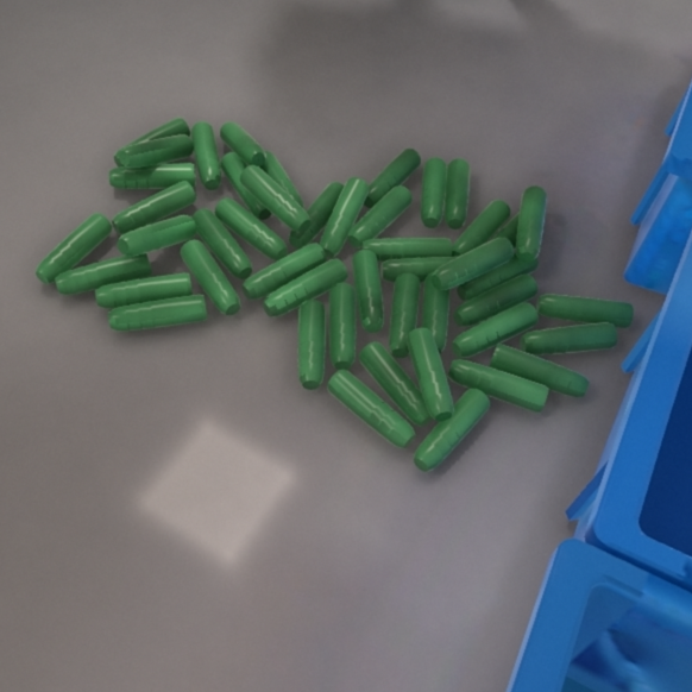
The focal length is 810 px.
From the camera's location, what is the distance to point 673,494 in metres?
0.187

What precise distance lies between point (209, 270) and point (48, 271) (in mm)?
41

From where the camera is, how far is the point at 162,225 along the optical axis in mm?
214

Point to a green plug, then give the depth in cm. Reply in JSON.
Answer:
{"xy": [347, 307], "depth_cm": 20.7}

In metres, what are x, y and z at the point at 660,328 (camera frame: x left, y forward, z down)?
(-0.060, 0.156, -0.003)

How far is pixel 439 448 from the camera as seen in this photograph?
0.185 m

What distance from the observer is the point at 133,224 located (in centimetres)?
22.1

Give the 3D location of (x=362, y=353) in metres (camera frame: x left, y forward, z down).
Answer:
(-0.004, 0.200, 0.002)

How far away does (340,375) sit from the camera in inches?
7.64

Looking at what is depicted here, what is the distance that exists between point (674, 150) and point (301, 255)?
0.306 ft

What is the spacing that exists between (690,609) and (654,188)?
5.27 inches

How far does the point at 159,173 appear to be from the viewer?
23.1 cm

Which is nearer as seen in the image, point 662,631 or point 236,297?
point 662,631

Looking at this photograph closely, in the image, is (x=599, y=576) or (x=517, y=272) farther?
(x=517, y=272)

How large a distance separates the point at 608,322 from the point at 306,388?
80 mm

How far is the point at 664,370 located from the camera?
150mm

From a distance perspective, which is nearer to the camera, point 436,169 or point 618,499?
point 618,499

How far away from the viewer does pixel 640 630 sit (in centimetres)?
13.4
